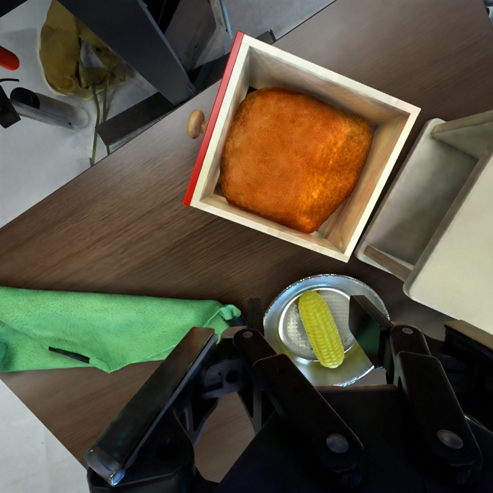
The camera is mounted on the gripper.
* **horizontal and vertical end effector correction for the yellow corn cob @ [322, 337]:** right 4.5 centimeters and down 8.5 centimeters
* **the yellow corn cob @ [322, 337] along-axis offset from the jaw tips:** 10.8 centimeters
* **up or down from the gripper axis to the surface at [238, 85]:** up
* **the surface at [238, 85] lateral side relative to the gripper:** left
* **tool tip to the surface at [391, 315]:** 20.7 centimeters
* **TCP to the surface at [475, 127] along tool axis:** 8.0 centimeters
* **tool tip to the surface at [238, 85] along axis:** 5.8 centimeters
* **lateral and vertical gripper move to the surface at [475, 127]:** right 14.0 centimeters and up 11.0 centimeters
